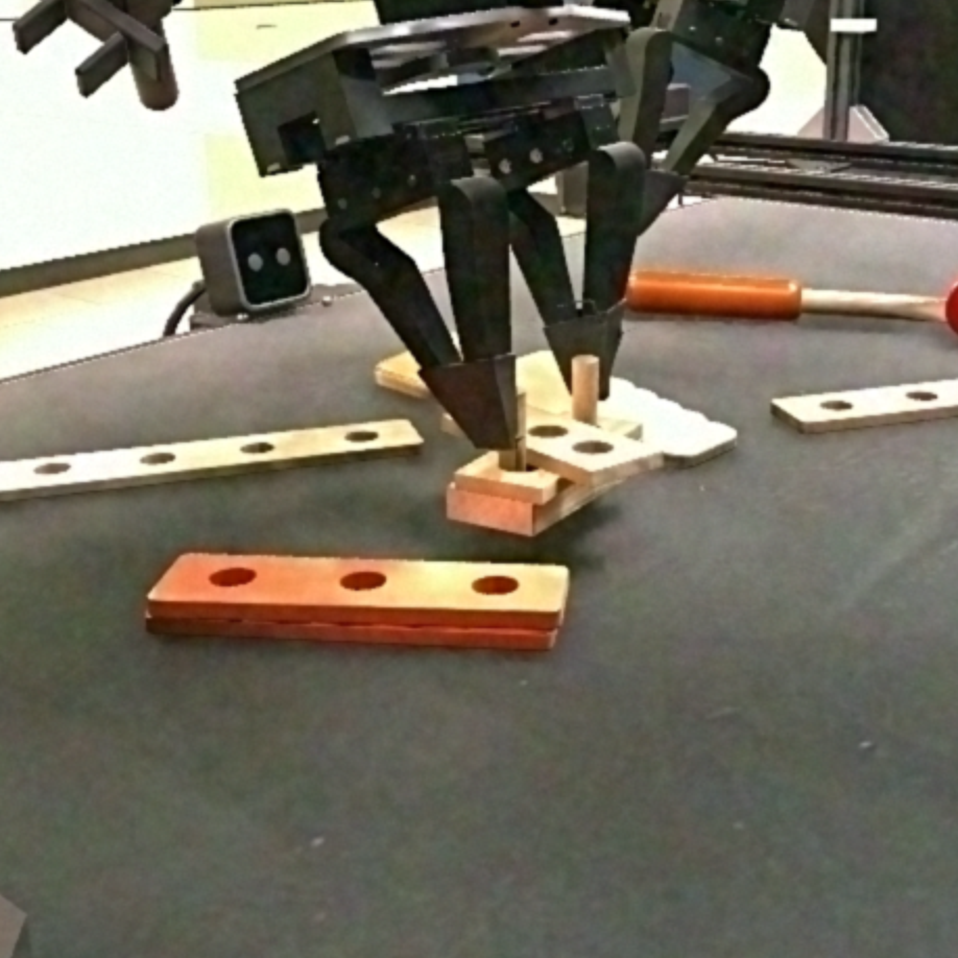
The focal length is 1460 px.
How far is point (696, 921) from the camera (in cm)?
27.1
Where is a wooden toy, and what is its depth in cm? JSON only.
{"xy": [468, 506], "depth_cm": 42.1}
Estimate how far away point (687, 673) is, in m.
0.363
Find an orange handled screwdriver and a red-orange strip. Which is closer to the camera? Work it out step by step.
Orange handled screwdriver: pixel (762, 305), depth: about 68.3 cm
Red-orange strip: pixel (257, 587), depth: about 38.8 cm
Comparison: 38.8 < 68.3
Closer to the camera: red-orange strip
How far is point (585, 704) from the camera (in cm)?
34.9
